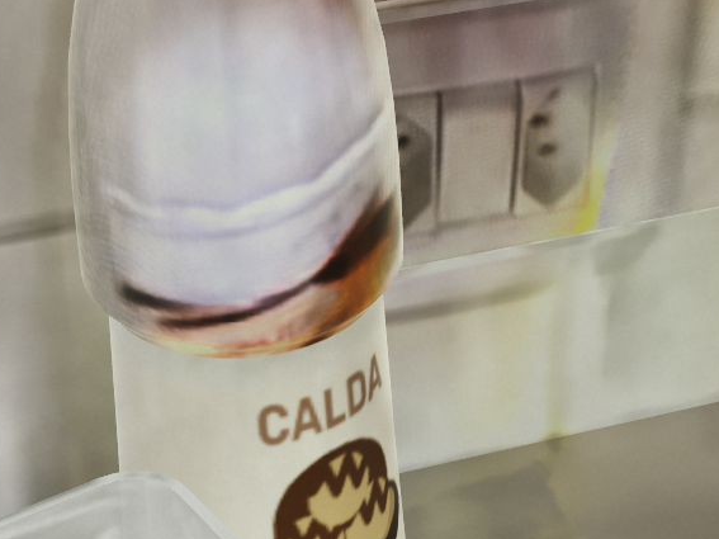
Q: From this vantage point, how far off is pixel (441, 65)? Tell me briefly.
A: Looks like 54.5 centimetres.
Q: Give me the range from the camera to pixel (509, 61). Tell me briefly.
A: Somewhere near 55.2 centimetres.
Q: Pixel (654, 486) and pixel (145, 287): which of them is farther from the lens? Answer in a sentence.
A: Pixel (654, 486) is more distant.
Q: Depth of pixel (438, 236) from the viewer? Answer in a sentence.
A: It's 57.4 centimetres away.
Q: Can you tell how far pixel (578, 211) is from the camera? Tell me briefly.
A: Approximately 58.7 centimetres.
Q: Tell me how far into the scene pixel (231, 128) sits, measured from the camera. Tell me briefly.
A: Looks like 44.1 centimetres.
